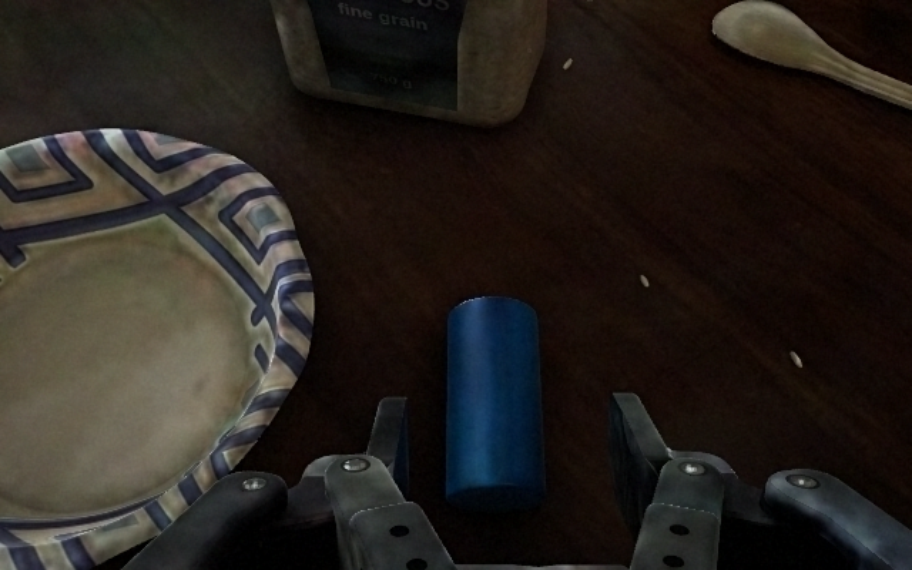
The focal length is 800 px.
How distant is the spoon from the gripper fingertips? 23.8 centimeters
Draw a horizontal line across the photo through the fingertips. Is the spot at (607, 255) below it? No
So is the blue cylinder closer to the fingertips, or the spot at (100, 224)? The blue cylinder
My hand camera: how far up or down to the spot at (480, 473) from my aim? Down 2.2 centimeters
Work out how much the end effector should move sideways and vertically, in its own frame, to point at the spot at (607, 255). Right 4.2 centimeters, up 2.0 centimeters
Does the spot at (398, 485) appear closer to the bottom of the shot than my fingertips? Yes
